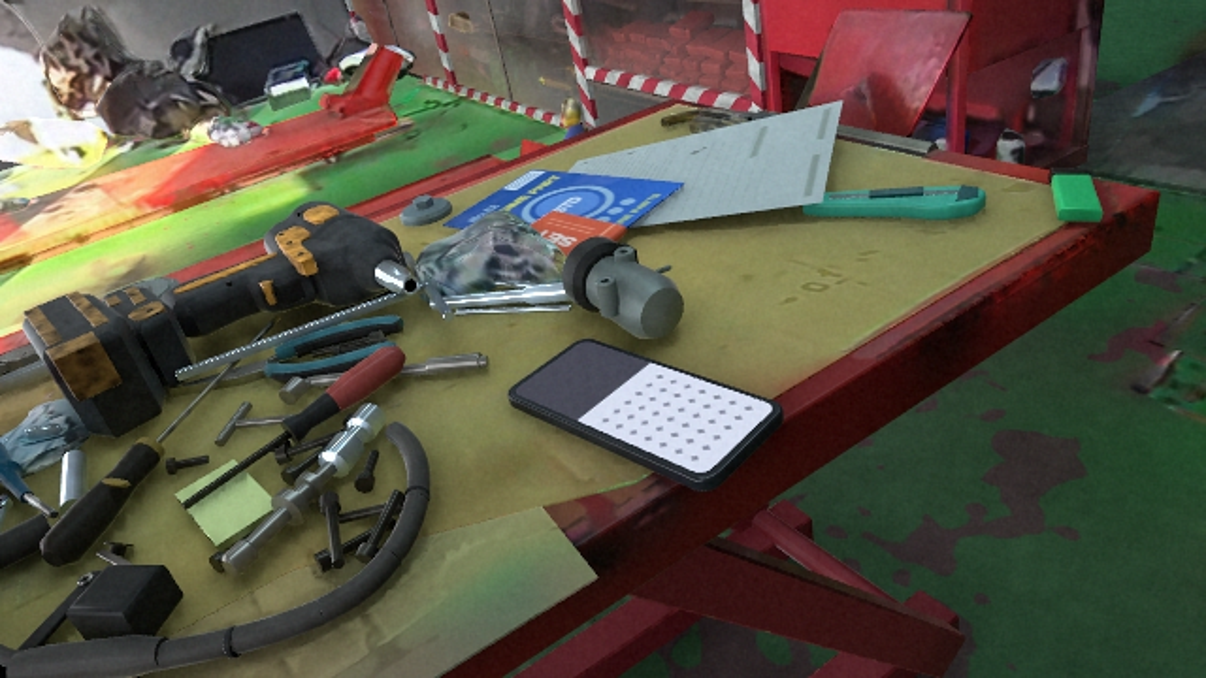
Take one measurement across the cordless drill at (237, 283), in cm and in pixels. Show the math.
Physical size ~ 26.0 cm
Edges: (56, 383), (362, 216)
Size in the image = sqrt((362 - 56)**2 + (383 - 216)**2) = 349 px
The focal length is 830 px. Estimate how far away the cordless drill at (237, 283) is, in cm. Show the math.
Depth = focal length * physical size / size in the image = 830 * 26.0 / 349 = 61.8 cm
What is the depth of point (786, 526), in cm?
119.7
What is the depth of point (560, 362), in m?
0.550
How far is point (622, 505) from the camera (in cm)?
43.9
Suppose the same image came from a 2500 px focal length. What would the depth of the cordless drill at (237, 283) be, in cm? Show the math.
Depth = focal length * physical size / size in the image = 2500 * 26.0 / 349 = 186.2 cm
